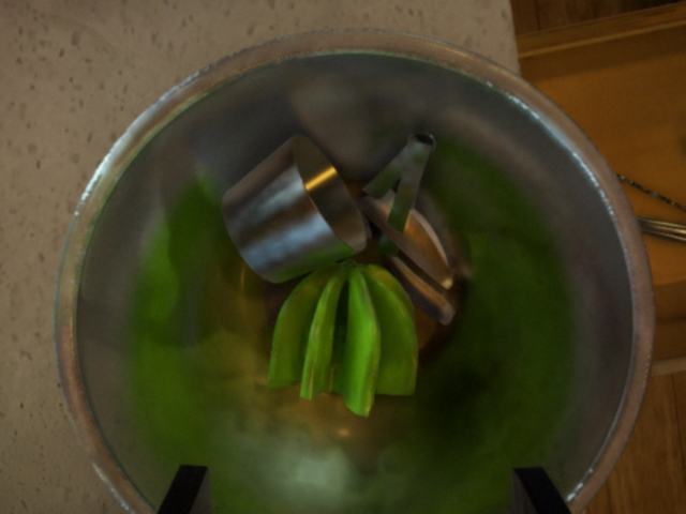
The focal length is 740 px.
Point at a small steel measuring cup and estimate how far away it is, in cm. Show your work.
Location: (274, 211)
Opposite edges: (259, 164), (321, 266)
Size in pixels = √((321 − 259)² + (266 − 164)²) = 119 px
Physical size ≈ 4.4 cm
Depth = focal length × physical size / size in pixels = 740 × 4.4 / 119 = 27.4 cm
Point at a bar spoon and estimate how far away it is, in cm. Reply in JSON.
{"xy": [679, 207], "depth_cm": 62.0}
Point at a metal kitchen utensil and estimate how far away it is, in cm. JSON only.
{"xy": [381, 200], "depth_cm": 30.3}
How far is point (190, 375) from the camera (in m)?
0.302
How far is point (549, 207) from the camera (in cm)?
27.4
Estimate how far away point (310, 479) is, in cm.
30.7
